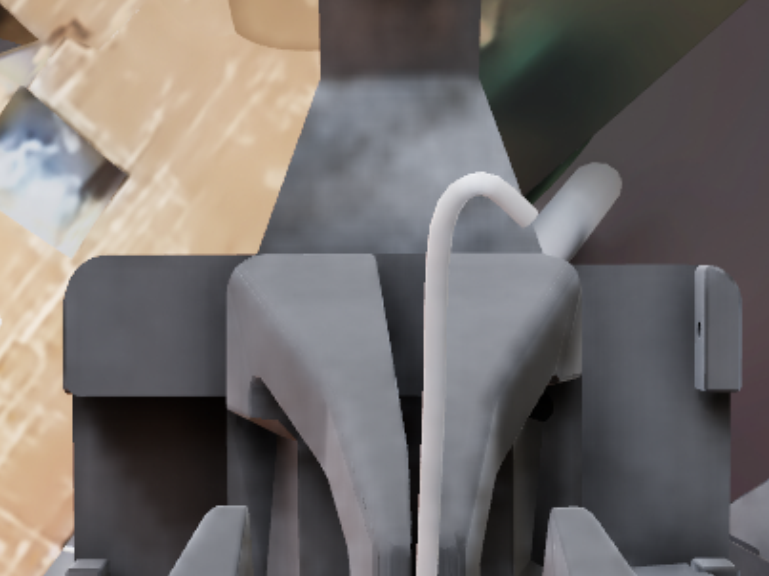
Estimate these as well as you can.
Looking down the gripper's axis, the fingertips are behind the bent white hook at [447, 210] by 0.4 inches.
